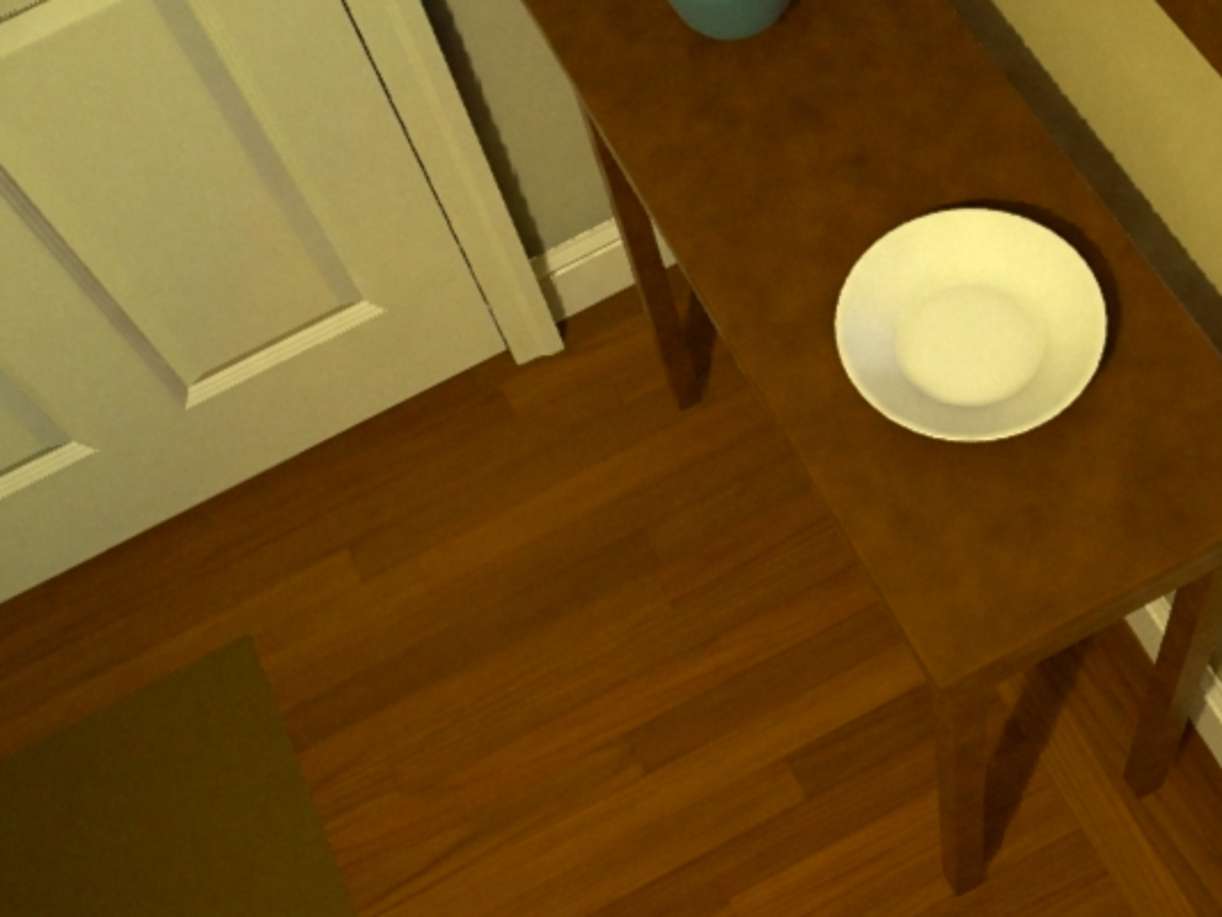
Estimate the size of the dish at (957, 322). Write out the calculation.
True span ≈ 17.5 cm
Edge pixels: (836, 325), (1105, 325)
Span in the image = 1105 - 836 = 269 px
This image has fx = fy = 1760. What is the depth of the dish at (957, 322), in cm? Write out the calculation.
Distance from the camera = focal length · true span / span in the image = 1760 · 17.5 / 269 = 114.5 cm
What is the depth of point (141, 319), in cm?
179.4
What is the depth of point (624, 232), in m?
1.735
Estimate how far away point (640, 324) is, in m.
2.146
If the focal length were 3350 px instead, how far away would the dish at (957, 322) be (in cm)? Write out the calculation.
Distance from the camera = focal length · true span / span in the image = 3350 · 17.5 / 269 = 217.9 cm
